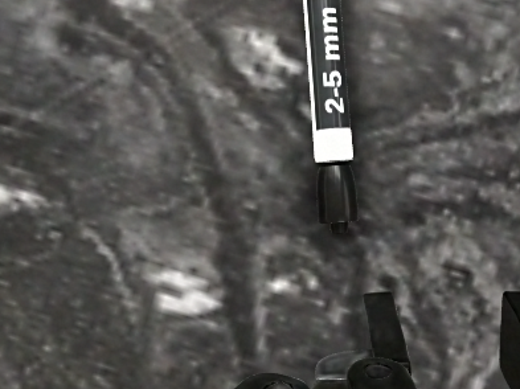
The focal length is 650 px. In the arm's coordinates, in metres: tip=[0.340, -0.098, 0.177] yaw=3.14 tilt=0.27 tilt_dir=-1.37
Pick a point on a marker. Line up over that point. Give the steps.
Marker: at (327, 12)
Going straight down, the gripper lands at: (415, 280)
Error right in the picture ≈ -0.032 m
Error up in the picture ≈ 0.105 m
Picture right, in the arm's axes = (cos(yaw), sin(yaw)) = (cos(3.14), sin(3.14)) = (-1.000, 0.002)
Picture up, in the arm's axes = (-sin(yaw), cos(yaw)) = (-0.002, -1.000)
Move = error right × picture right + error up × picture up = -0.032 × (-1.000, 0.002) + 0.105 × (-0.002, -1.000) = (0.032, -0.105) m
Goal = tip + move = (0.340, -0.098) + (0.032, -0.105) = (0.372, -0.203) m
Distance to move = √(0.032² + (-0.105)²) = 0.110 m
Already lined up (within 0.02 m)? 0.110 ≥ 0.02, so no
